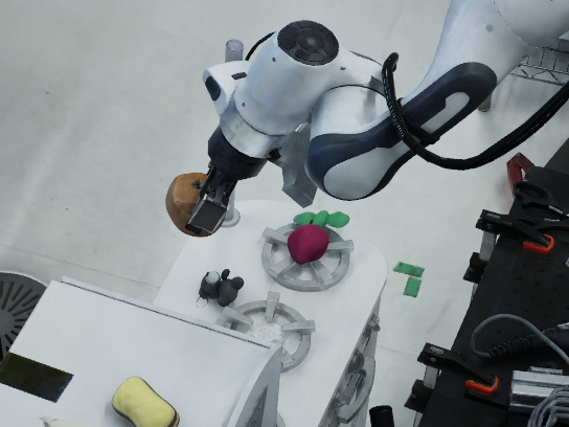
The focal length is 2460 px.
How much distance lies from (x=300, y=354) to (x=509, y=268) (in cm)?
36.4

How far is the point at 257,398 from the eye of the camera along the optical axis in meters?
2.987

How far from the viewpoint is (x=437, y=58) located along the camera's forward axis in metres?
2.754

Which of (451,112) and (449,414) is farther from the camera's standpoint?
(449,414)

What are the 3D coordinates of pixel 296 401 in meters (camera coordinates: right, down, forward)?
(0.017, 0.266, 3.482)

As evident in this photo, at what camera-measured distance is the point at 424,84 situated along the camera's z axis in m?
2.759

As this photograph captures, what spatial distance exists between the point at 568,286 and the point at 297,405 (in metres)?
0.439

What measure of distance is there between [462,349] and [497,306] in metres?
0.092

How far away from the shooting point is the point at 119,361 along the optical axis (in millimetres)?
3021

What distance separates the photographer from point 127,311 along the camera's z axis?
307.7 cm

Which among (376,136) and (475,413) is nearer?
(376,136)

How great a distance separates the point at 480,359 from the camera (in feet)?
10.519

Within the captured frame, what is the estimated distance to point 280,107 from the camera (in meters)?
2.854

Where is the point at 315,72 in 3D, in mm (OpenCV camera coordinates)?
(35, -161, 2814)

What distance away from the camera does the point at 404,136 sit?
2739mm

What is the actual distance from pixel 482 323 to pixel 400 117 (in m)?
0.472

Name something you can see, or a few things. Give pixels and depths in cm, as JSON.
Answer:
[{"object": "yellow plush", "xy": [155, 409], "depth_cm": 291.1}, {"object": "plush beet", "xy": [312, 244], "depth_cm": 360.8}, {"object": "scissors", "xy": [558, 224], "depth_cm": 337.9}]
